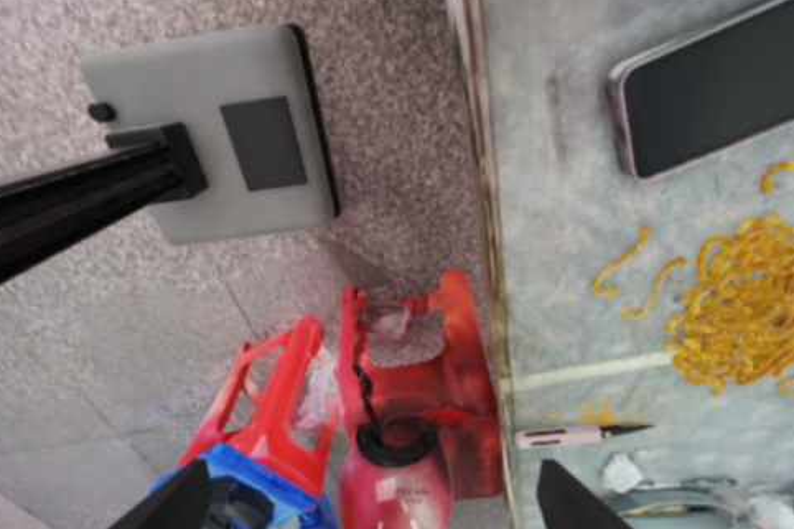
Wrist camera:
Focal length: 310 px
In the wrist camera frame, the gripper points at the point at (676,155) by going up.
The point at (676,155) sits 20.6 cm from the camera.
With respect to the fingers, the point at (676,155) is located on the right.
